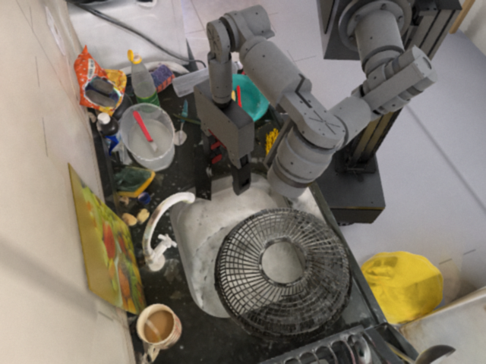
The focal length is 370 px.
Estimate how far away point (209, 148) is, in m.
1.004
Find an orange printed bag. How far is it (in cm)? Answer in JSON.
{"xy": [91, 82], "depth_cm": 102.4}
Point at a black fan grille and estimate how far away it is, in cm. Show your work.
Location: (342, 274)
Edge pixels: (234, 226), (332, 324)
Span in the image = sqrt((332 - 234)^2 + (324 - 226)^2) = 139 px
Actual span: about 33.5 cm
Distance from the camera = focal length * actual span / span in the image = 370 * 33.5 / 139 = 89.2 cm
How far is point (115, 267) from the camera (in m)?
0.776
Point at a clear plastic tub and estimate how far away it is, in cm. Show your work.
Location: (162, 123)
Edge pixels: (146, 103), (146, 169)
Span in the image = 169 - 103 = 66 px
Actual span: about 20.8 cm
Distance from the camera = focal length * actual span / span in the image = 370 * 20.8 / 66 = 116.6 cm
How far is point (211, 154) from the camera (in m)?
1.050
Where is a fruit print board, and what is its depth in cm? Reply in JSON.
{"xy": [97, 232], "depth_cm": 74.1}
